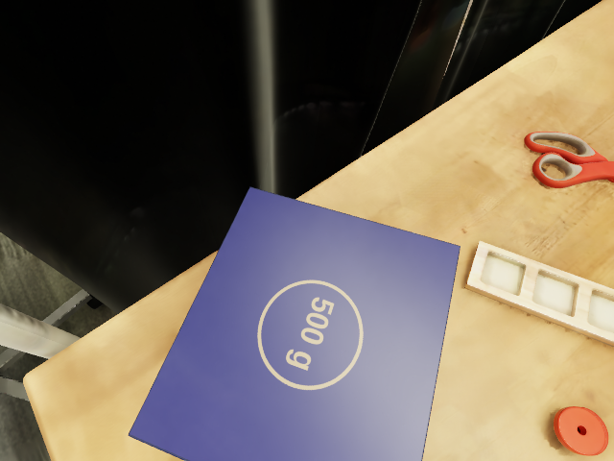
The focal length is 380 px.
Operator: the depth at the blue box at 357,375? I need it in inches. Use a full sentence.
Robot: Seen from the camera, the blue box at 357,375 lies at a depth of 9.6 in.
Operator: Going by depth from the camera, is the red disc at 587,447 the nearer one relative to the scissors at 579,165?
Robot: yes
Operator: What's the depth of the wooden tray at 496,273 in this frame? I need it in inches. Use a full sentence.
Robot: The wooden tray at 496,273 has a depth from the camera of 15.6 in.
Operator: Depth estimate for point 377,141, please. I need it in inches. Use a full sentence.
Robot: The photo places point 377,141 at a depth of 54.0 in.
Operator: Let me check the distance from the scissors at 579,165 to the wooden tray at 496,273. I need it in inches. Use a full sentence.
Robot: A straight line from the scissors at 579,165 to the wooden tray at 496,273 would be 6.9 in long.
